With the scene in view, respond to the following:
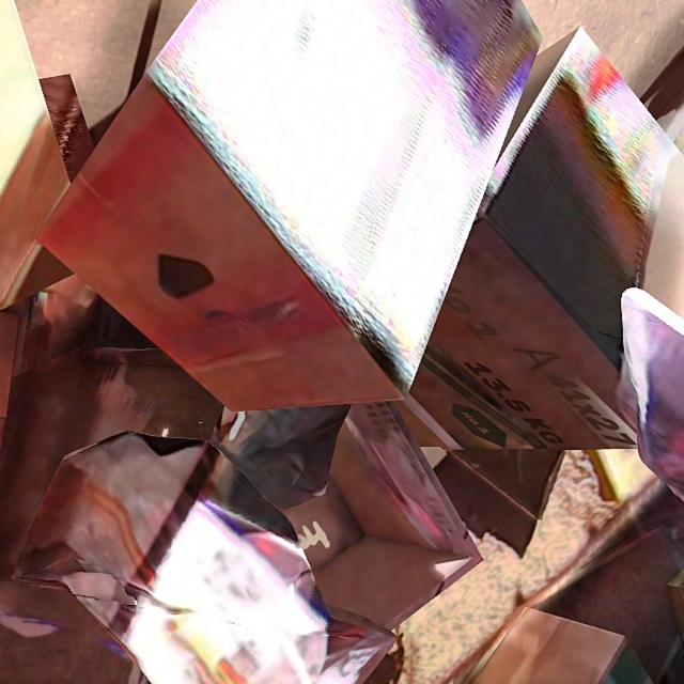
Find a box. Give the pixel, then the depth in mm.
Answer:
(316,268), 465 mm

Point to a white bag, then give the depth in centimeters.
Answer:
[182, 552], 81.9 centimeters

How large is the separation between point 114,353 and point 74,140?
343 mm

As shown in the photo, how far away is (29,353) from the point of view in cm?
80.7

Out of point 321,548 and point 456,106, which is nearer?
point 456,106

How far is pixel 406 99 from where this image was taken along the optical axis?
1.764 feet

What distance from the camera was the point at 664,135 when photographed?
75.0 centimetres

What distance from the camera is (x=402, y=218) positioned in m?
0.518

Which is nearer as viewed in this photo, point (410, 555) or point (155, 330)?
point (155, 330)

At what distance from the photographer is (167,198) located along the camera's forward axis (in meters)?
0.483

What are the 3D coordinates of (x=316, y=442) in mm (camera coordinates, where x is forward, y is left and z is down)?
(942, 36, 146)

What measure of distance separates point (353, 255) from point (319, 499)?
0.877m

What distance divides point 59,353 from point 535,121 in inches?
24.67

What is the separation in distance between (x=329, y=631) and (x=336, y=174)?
0.641 meters

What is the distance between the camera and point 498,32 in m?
0.619

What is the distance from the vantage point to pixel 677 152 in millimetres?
758

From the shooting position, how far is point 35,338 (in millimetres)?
796

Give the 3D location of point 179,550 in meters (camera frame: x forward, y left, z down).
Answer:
(0.818, 0.205, 0.263)

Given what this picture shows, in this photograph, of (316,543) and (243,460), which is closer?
(243,460)
